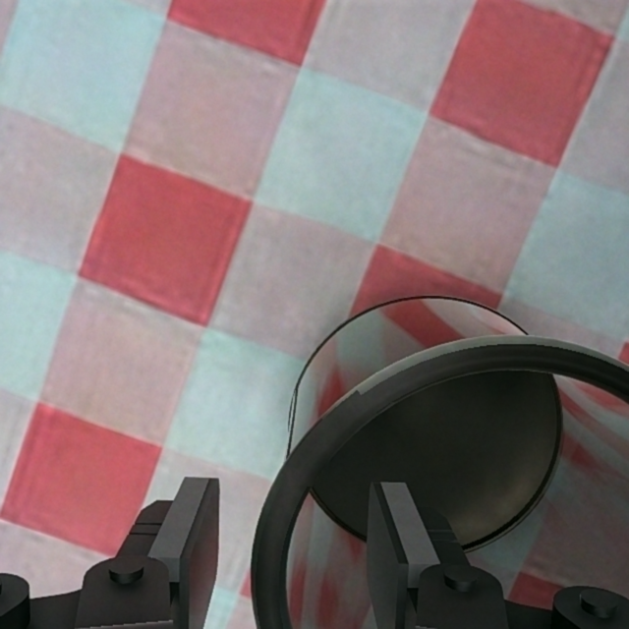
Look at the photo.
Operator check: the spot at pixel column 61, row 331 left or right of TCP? left
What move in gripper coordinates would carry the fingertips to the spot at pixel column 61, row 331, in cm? left by 7.1, up by 2.7 and forward by 8.4
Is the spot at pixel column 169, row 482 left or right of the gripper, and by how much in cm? left by 4.0
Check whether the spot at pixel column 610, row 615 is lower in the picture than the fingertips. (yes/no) Yes.
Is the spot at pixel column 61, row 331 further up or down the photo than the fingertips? Up.
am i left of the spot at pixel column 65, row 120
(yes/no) No.
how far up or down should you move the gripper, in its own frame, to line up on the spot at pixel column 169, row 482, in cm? down by 2.1
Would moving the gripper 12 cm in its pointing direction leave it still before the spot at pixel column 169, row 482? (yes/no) No.
